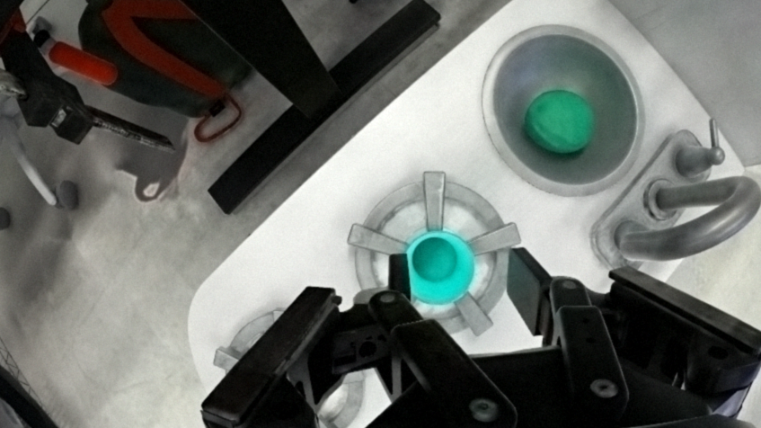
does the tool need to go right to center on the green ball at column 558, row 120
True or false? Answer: true
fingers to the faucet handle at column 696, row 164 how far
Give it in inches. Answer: ~10.9 in
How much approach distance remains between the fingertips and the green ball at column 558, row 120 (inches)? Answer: ~7.6 in
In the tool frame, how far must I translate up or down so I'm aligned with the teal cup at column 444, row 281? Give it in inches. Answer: down: 2.8 in
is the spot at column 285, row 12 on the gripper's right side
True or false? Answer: false
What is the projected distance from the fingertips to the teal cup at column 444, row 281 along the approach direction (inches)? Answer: ~5.3 in
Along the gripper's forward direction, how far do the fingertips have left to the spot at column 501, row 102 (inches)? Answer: ~9.3 in
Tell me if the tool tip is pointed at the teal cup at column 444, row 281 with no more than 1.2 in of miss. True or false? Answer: false
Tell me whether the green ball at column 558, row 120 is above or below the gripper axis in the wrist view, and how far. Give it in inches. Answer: up: 2.1 in
